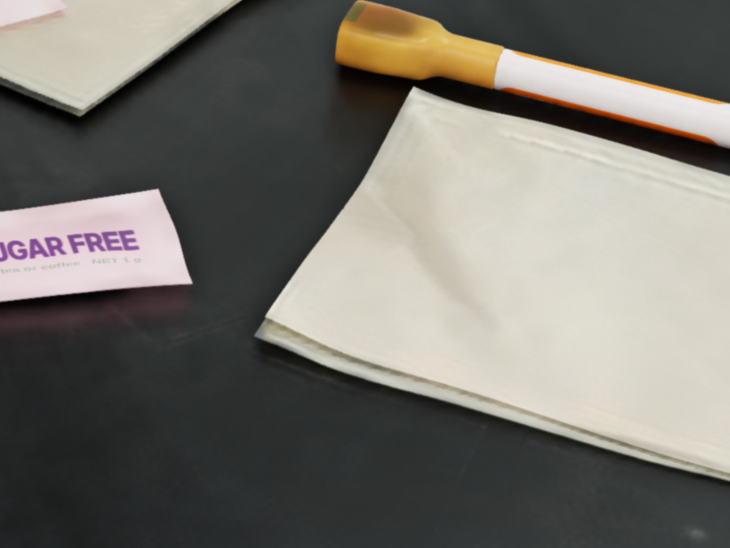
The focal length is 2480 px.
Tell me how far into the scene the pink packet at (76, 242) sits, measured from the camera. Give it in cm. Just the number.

53.4

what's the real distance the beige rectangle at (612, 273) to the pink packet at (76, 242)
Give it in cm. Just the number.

11.7

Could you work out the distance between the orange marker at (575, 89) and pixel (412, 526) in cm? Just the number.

15.6

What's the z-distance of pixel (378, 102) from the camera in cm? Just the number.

59.8

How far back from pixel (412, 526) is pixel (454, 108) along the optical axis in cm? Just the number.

11.2

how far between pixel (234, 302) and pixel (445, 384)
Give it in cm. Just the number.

5.2

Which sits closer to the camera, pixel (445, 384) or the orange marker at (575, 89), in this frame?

pixel (445, 384)

